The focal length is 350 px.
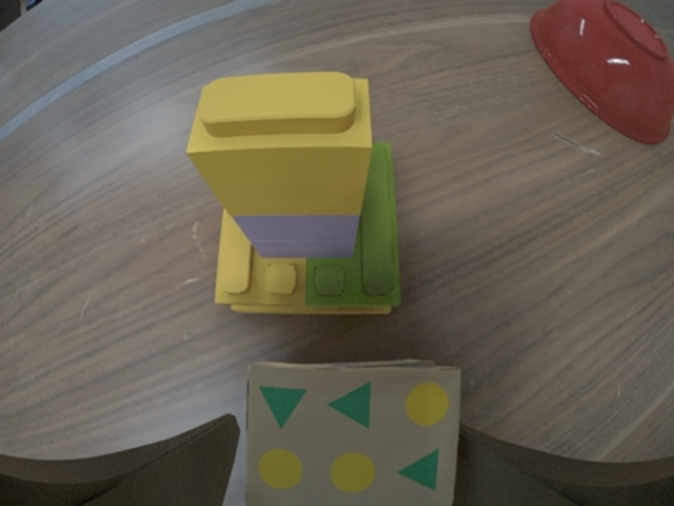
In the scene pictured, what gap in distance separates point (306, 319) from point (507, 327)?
0.296 feet

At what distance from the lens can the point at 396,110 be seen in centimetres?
17.5

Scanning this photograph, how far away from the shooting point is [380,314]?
144 mm

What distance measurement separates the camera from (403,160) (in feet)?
0.542

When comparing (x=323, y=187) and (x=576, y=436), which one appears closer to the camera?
(x=323, y=187)

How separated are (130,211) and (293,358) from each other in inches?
4.45

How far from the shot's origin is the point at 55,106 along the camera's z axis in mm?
183

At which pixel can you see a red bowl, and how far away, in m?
[613, 85], 0.161 m

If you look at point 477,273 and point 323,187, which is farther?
point 477,273

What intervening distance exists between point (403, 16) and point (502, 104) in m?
0.097

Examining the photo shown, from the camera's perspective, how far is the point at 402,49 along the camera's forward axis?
19.0cm

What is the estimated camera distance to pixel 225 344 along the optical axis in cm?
14.0

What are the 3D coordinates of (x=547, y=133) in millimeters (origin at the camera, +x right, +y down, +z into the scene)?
(127, -72, 174)

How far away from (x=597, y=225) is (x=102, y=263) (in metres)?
0.269

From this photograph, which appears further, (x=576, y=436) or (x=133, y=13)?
(x=133, y=13)

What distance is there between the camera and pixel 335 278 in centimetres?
11.3

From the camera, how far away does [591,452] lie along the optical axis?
122 millimetres

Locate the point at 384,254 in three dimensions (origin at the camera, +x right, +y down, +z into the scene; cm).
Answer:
(1.6, 0.1, 11.5)
